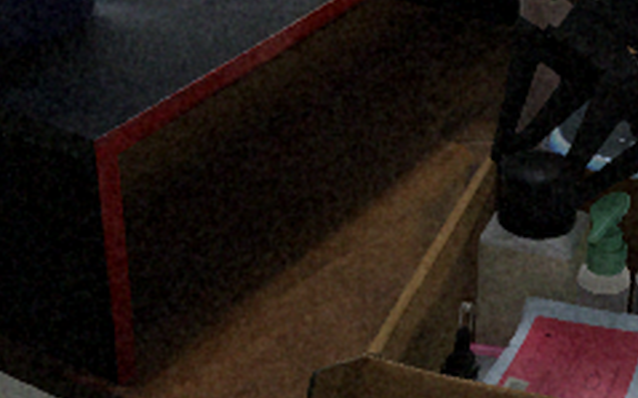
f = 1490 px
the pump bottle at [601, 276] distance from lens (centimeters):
81.2
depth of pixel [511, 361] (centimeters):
75.2
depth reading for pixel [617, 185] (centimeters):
83.3
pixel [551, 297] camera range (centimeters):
81.9
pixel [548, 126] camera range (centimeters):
83.8
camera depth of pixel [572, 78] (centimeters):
83.2
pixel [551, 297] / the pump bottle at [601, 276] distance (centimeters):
3.0
